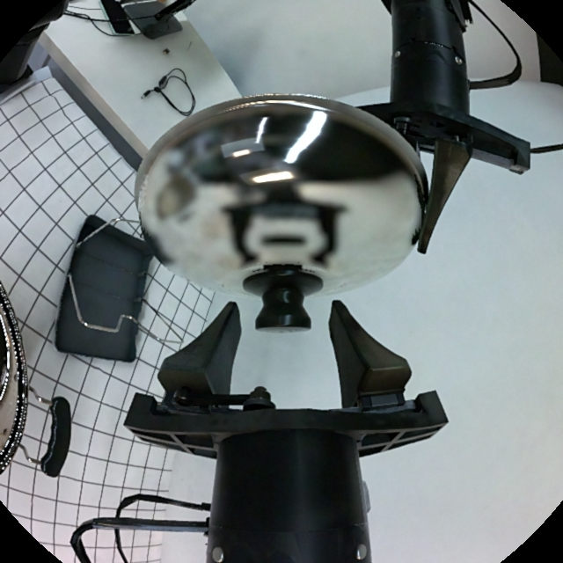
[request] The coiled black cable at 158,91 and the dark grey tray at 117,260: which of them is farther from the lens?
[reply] coiled black cable
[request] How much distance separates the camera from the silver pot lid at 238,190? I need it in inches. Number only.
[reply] 3.6
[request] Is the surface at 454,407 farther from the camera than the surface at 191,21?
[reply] Nope
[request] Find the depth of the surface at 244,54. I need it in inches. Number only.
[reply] 35.3
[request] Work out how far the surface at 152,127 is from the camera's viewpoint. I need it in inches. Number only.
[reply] 16.1
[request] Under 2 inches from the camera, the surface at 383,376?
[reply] Nope
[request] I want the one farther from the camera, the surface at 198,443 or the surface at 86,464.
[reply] surface at 86,464
